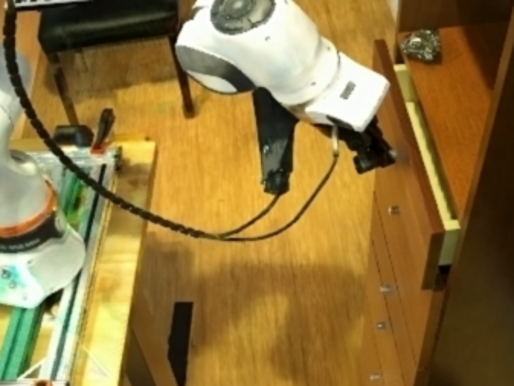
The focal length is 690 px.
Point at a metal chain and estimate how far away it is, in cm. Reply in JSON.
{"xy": [432, 38], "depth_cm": 93.0}
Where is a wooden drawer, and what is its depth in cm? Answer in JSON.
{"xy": [382, 254], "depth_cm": 124.8}
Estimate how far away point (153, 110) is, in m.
2.557
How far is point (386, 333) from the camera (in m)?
1.283
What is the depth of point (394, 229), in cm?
109.9
